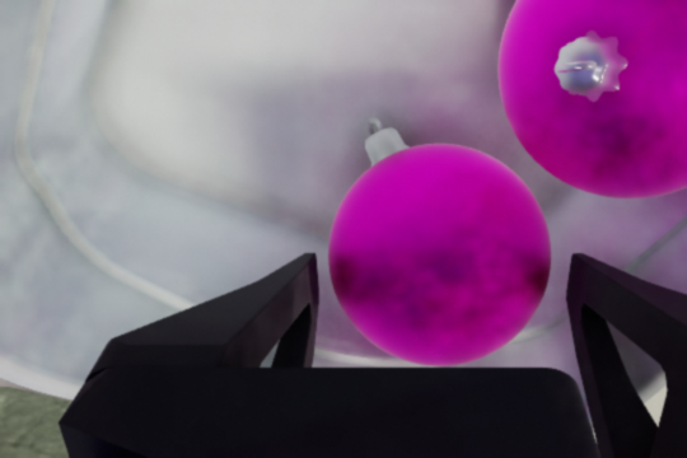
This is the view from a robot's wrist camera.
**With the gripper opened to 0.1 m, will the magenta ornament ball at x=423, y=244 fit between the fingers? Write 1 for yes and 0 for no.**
1

